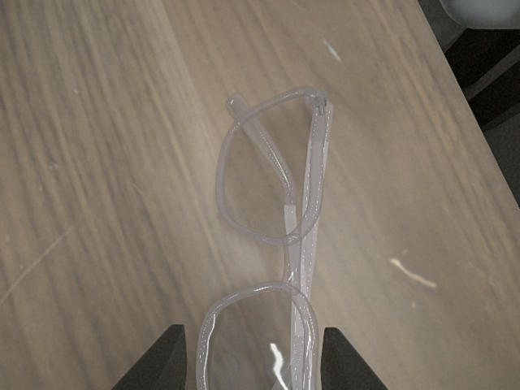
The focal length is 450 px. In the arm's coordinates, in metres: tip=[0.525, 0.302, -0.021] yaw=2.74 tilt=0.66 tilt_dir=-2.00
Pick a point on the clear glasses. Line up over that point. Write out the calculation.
Clear glasses: pixel (292, 132)
Going straight down, the gripper lands at: (252, 326)
Gap right in the image: about 0.012 m
Gap up in the image: about 0.068 m
Image right, in the arm's axes = (cos(yaw), sin(yaw)) = (cos(2.74), sin(2.74)) = (-0.920, 0.391)
Image up, in the arm's axes = (-sin(yaw), cos(yaw)) = (-0.391, -0.920)
Move = gap right * image right + gap up * image up = 0.012 * (-0.920, 0.391) + 0.068 * (-0.391, -0.920) = (-0.038, -0.058) m
Goal = tip + move = (0.525, 0.302) + (-0.038, -0.058) = (0.487, 0.244) m
Length of the move = sqrt((-0.038)^2 + (-0.058)^2) = 0.069 m
Lined up before moving (within 0.02 m)? 0.069 >= 0.02, so no
